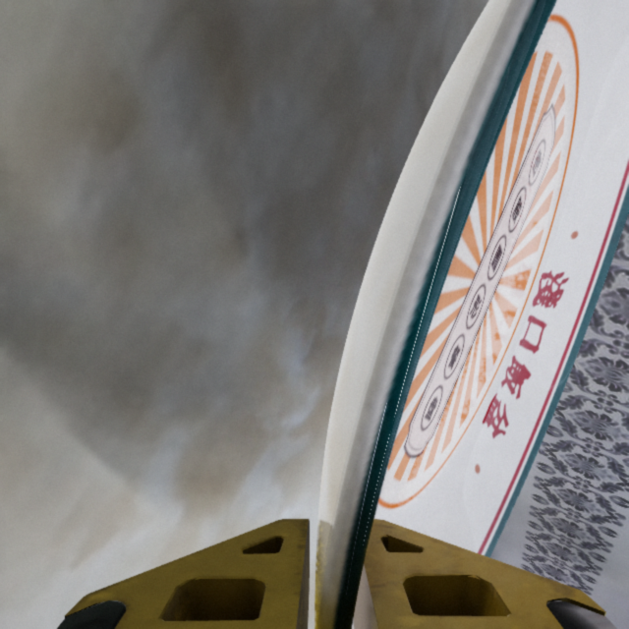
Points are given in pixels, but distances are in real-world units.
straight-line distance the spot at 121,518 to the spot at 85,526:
11 mm.
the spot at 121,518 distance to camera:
154 mm.
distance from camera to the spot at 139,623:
65 mm.
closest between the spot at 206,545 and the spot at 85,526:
The spot at 85,526.
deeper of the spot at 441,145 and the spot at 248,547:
The spot at 248,547.
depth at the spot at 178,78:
122 mm.
